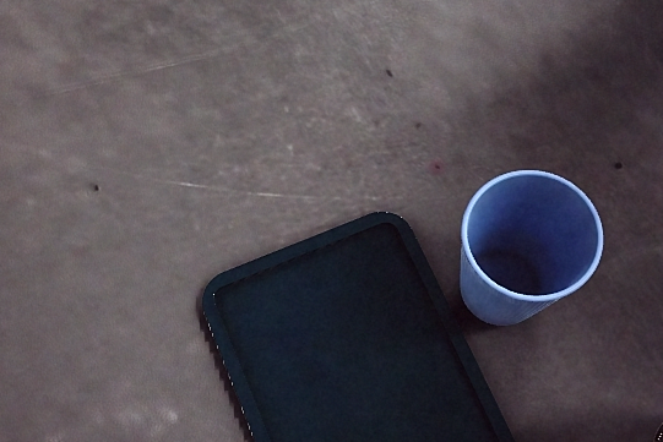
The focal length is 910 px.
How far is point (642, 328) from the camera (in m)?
0.634
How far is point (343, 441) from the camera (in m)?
0.619
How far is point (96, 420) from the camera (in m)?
0.640
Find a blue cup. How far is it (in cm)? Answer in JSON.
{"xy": [517, 219], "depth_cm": 61.0}
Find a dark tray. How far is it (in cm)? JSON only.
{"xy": [300, 325], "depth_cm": 64.5}
